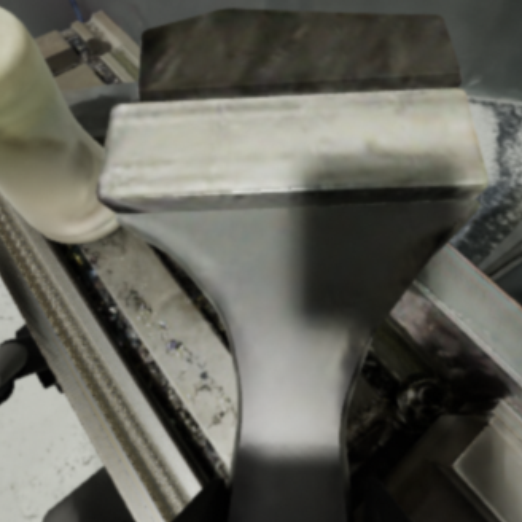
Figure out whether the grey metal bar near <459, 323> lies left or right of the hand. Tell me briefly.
Going by the photo, right.

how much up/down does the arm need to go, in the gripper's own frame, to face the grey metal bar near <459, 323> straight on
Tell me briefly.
That's 0.018 m up, gripper frame.

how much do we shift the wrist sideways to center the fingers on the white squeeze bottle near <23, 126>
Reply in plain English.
0.155 m left to line up with the white squeeze bottle near <23, 126>.

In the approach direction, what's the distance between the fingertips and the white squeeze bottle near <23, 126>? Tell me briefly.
0.134 m more.

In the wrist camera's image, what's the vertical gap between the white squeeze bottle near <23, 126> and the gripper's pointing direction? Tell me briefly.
Target offset 0.105 m up.

